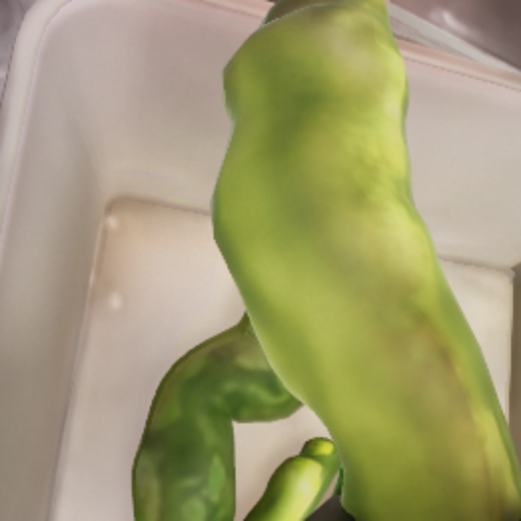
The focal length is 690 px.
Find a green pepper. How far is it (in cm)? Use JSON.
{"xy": [306, 240], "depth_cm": 9.3}
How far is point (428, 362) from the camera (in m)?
0.089
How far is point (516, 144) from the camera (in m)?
0.254
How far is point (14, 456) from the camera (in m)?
0.207
